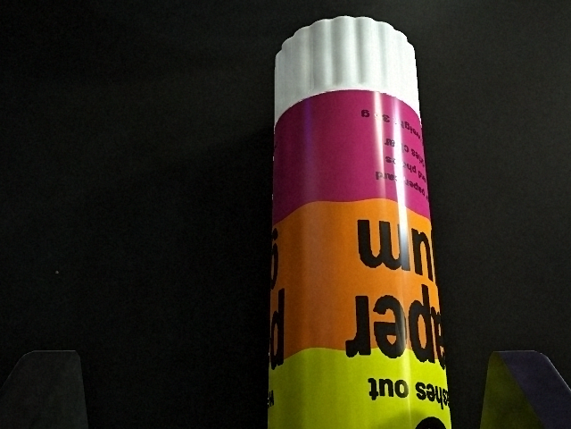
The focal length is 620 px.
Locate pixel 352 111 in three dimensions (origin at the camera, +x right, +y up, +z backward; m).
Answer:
(0.012, 0.019, -0.113)

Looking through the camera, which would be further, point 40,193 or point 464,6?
point 464,6

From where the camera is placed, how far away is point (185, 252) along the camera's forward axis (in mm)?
134

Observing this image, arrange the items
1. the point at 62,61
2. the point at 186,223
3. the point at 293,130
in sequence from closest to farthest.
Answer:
the point at 293,130, the point at 186,223, the point at 62,61

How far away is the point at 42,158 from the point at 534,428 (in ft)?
0.391

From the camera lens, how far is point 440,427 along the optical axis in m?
0.093

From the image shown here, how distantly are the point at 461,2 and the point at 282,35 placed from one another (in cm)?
4.8

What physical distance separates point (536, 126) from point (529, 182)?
0.61 inches

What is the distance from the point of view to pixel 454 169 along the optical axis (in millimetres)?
141

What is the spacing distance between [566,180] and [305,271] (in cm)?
7.2

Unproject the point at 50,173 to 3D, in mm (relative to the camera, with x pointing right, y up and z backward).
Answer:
(-54, 9, -144)

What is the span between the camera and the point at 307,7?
16.4cm

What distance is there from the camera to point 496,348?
0.124m

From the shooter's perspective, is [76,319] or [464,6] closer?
[76,319]

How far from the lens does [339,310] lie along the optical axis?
97mm

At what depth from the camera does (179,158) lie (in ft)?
0.475

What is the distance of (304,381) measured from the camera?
3.73 inches
